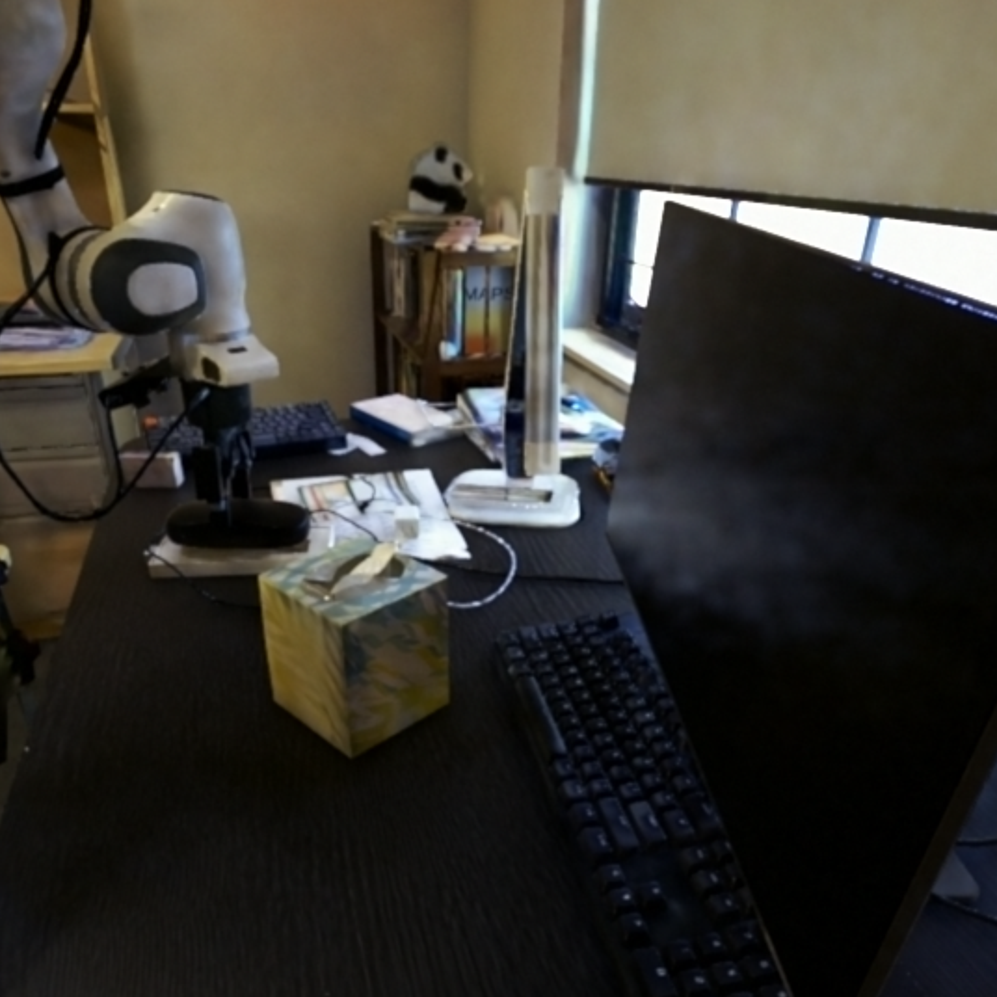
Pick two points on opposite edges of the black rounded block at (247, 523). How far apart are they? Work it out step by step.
Physical size: about 16.8 cm
Edge pixels: (165, 523), (310, 523)
Size in the image = 310 - 165 = 145 px
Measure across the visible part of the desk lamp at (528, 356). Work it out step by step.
Physical size: about 39.8 cm
Edge pixels: (518, 481), (544, 167)
Size in the image = sqrt((544 - 518)^2 + (481 - 167)^2) = 315 px
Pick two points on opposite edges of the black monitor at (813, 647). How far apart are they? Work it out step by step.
Physical size: about 32.0 cm
Edge pixels: (764, 933), (880, 266)
Size in the image = sqrt((880 - 764)^2 + (933 - 266)^2) = 677 px
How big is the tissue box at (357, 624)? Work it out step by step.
Physical size: about 18.2 cm
Edge pixels: (348, 539), (372, 747)
Size in the image = sqrt((372 - 348)^2 + (747 - 539)^2) = 209 px
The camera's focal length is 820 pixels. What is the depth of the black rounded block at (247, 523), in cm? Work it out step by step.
Depth = focal length * physical size / size in the image = 820 * 16.8 / 145 = 95.0 cm
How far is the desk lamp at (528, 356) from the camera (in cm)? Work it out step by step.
Depth = focal length * physical size / size in the image = 820 * 39.8 / 315 = 103.6 cm
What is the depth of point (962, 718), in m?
0.28
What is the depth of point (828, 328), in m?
0.39
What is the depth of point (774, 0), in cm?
113.8
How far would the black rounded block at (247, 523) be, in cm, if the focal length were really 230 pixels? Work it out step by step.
Depth = focal length * physical size / size in the image = 230 * 16.8 / 145 = 26.6 cm
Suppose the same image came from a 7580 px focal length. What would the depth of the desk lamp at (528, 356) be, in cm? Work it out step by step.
Depth = focal length * physical size / size in the image = 7580 * 39.8 / 315 = 957.7 cm
